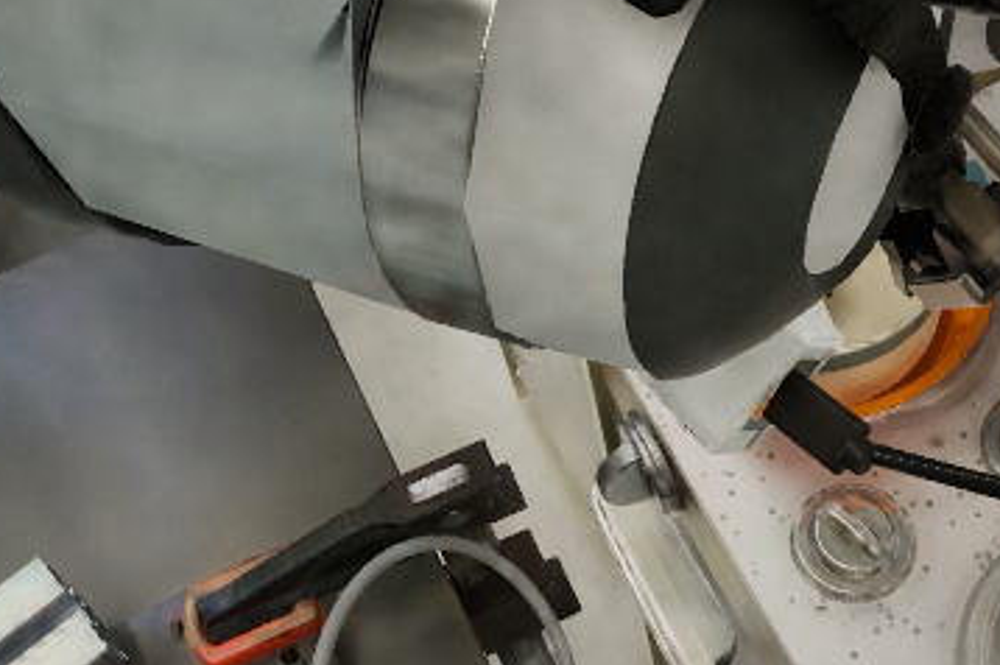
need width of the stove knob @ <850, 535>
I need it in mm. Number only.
36
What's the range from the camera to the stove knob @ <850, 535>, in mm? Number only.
686
